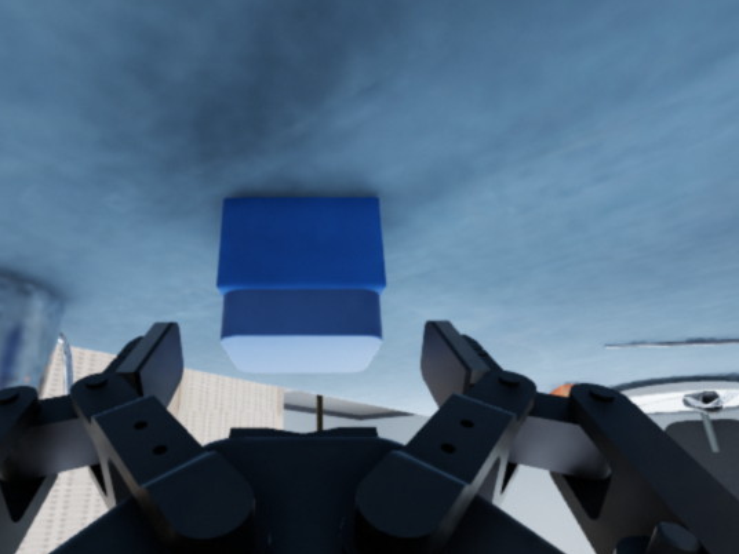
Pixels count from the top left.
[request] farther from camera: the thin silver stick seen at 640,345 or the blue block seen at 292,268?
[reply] thin silver stick
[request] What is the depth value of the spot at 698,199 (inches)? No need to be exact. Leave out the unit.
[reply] 8
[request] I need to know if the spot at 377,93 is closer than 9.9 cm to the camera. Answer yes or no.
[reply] no
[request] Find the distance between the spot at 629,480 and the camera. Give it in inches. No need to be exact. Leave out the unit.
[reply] 3
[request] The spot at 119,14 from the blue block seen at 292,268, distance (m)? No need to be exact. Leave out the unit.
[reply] 0.09
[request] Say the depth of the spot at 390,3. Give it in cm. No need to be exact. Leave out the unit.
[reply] 11
